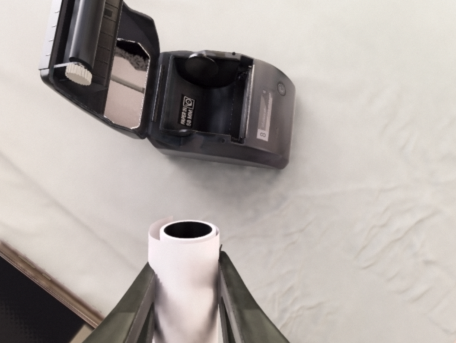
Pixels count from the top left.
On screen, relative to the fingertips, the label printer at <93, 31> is higher.
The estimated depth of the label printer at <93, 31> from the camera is 0.080 meters.
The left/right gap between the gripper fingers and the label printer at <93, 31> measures 0.039 meters left.
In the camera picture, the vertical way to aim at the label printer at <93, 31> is up.
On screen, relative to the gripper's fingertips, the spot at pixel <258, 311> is lower.
